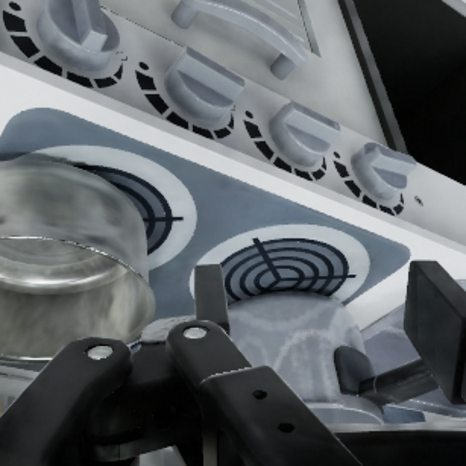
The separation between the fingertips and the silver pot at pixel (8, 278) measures 9.9 inches.
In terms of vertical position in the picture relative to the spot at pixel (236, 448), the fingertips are further up.
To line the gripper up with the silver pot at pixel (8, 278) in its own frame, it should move 5.7 inches left and 3.0 inches down.
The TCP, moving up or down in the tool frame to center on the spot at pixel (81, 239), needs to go 0.8 inches down.
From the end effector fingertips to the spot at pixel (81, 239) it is 5.3 inches.
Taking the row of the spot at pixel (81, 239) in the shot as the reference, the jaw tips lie below it.
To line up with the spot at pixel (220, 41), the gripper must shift left.
